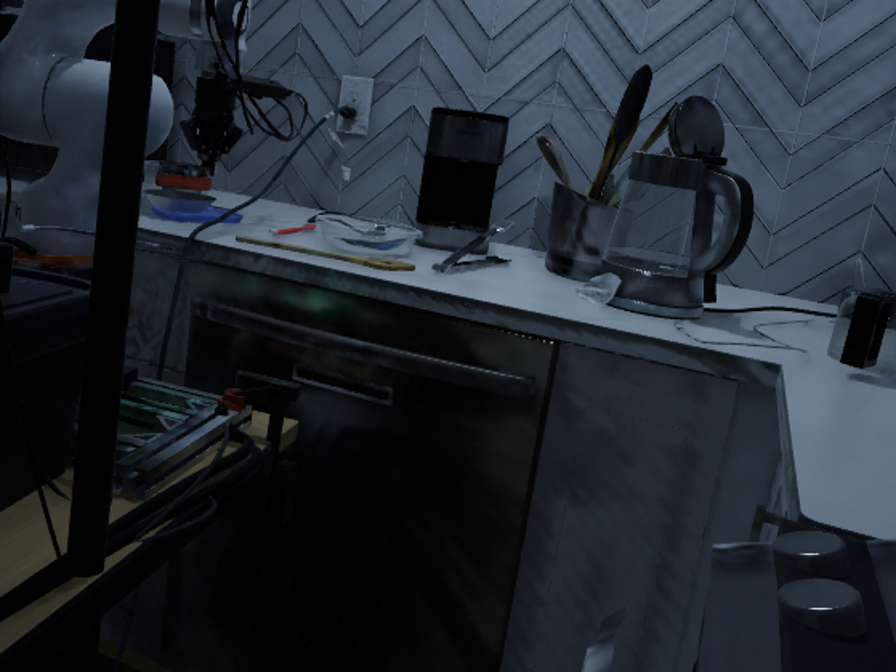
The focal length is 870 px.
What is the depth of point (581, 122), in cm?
174.0
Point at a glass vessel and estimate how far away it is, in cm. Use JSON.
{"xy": [669, 188], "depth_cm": 123.6}
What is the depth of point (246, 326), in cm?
135.2
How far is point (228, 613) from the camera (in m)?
1.506
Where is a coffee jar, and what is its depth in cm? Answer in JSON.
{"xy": [885, 342], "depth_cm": 104.9}
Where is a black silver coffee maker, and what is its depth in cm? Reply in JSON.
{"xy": [448, 180], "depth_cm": 170.8}
